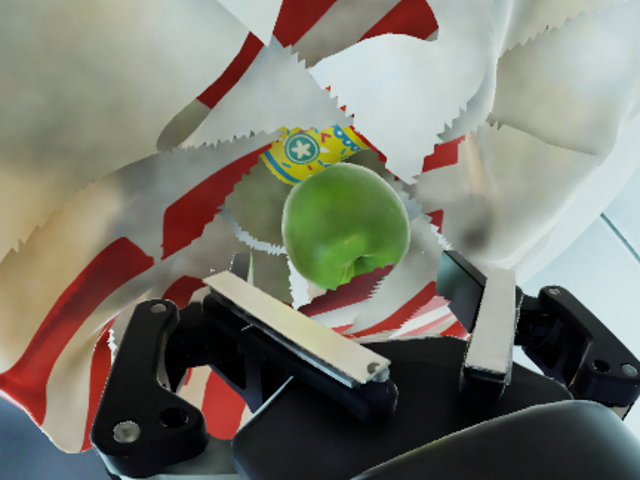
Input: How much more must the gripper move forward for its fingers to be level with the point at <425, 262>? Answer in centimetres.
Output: 8.9 centimetres
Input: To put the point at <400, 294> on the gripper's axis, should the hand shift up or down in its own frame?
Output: Down
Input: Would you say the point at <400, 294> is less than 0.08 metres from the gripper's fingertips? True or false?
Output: False
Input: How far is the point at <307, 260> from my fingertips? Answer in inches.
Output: 1.3 inches
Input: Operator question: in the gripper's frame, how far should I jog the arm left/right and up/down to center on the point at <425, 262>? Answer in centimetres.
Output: 8.4 centimetres to the right; 4.8 centimetres down
